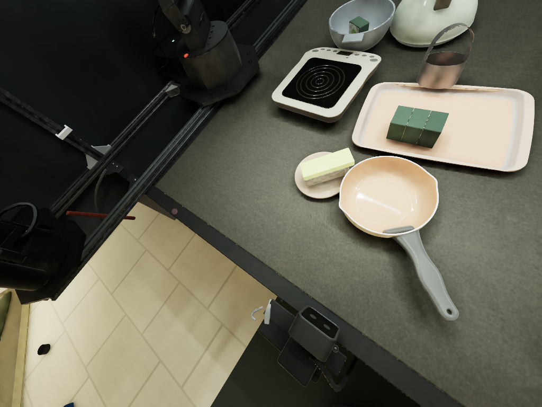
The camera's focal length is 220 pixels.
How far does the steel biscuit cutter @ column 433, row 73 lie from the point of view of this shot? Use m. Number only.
0.340
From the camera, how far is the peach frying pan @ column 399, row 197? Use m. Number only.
0.310
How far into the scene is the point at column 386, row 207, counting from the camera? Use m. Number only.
0.310
